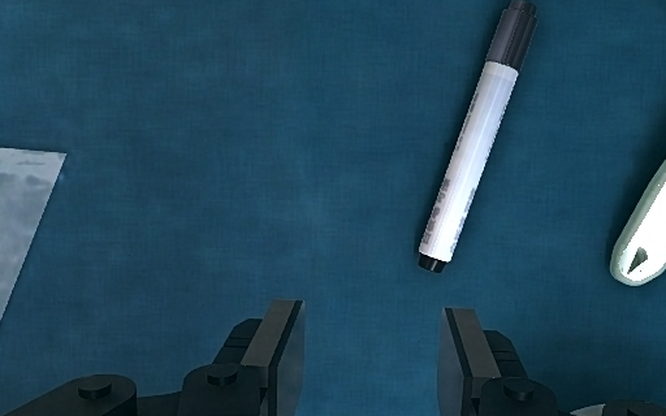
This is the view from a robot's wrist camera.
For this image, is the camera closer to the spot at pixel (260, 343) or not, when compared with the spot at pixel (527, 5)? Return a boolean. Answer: true
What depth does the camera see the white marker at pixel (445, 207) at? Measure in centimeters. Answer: 33.5 centimeters
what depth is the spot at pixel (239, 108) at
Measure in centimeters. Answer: 35.6 centimeters
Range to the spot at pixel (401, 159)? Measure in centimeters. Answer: 35.2 centimeters
